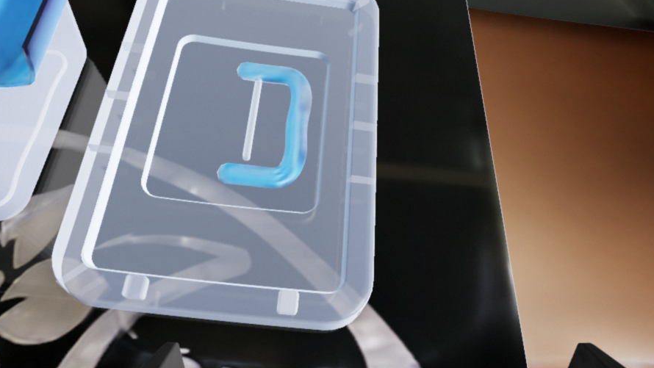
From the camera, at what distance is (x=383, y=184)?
338mm

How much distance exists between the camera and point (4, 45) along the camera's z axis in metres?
0.220

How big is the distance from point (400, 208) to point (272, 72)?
140 millimetres

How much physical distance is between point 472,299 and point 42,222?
0.283 metres

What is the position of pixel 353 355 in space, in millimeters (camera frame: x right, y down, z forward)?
(17, 105, 284)

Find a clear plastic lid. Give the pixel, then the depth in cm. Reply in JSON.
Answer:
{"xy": [209, 224], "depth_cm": 29.7}

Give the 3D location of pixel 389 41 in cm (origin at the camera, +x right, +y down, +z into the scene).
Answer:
(5.4, -12.4, 39.8)

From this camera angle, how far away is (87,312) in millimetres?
275

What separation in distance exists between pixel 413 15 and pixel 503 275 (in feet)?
0.787

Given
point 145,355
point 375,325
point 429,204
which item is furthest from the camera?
point 429,204

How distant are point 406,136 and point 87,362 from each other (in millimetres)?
260

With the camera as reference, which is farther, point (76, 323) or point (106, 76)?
point (106, 76)

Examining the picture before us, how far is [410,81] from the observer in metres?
0.382

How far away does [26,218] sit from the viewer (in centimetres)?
29.4

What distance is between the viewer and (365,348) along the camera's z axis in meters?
0.287

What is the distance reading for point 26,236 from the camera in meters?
0.289

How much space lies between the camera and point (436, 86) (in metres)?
0.384

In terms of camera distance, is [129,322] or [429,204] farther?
[429,204]
